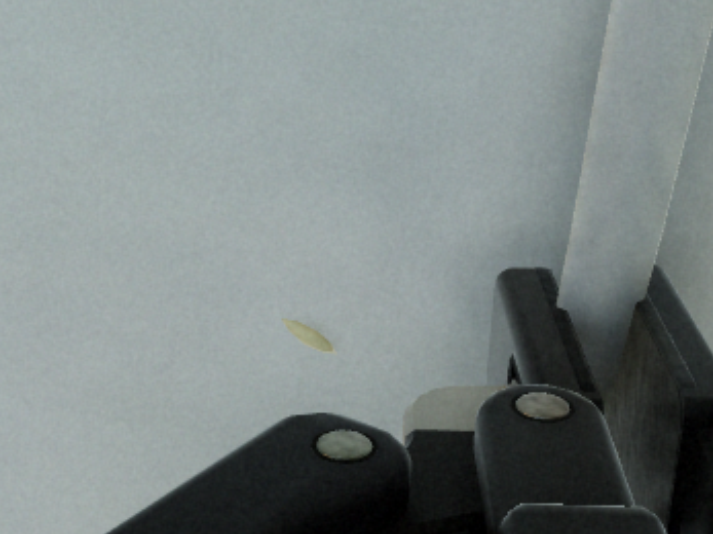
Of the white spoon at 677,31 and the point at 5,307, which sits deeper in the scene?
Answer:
The point at 5,307
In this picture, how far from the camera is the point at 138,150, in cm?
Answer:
16.9 cm
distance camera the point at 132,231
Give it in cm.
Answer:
17.6 cm
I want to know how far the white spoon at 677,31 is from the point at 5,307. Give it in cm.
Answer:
9.9 cm
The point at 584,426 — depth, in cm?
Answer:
12.1 cm
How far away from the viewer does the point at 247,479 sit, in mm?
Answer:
112 mm
